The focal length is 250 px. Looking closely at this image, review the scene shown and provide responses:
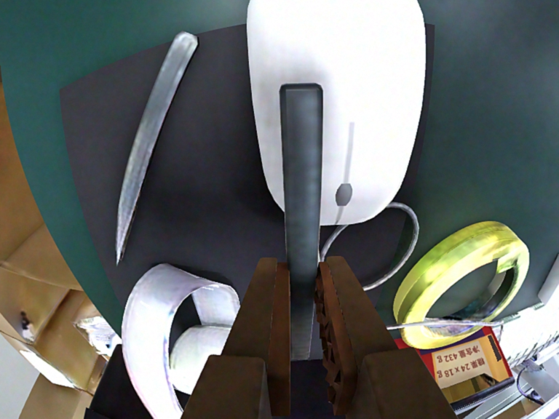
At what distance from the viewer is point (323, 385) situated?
0.163 metres

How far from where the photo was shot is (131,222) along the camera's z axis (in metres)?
0.120

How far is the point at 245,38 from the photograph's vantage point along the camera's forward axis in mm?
80

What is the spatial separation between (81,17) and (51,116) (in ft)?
0.187

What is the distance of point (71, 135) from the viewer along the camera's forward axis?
9.8 cm

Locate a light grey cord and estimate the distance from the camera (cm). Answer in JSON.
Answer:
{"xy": [410, 214], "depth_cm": 11.3}

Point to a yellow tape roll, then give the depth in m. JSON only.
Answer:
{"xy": [439, 275], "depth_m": 0.114}

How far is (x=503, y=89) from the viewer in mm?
82

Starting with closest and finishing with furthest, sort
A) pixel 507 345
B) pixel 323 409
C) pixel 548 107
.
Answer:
pixel 548 107, pixel 323 409, pixel 507 345

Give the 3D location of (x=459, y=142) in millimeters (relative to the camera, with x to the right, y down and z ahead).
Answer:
(87, -33, 99)

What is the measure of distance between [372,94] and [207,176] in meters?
0.077

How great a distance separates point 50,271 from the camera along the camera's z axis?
33.9 centimetres

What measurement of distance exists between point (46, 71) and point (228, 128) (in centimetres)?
11.5

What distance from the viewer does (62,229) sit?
131 millimetres

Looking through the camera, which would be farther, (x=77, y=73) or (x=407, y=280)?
(x=407, y=280)

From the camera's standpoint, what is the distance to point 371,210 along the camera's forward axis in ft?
0.296

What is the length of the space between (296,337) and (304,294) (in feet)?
0.073

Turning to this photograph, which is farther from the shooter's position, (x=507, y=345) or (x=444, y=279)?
(x=507, y=345)

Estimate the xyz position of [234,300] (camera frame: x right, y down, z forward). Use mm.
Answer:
(-28, 55, 146)
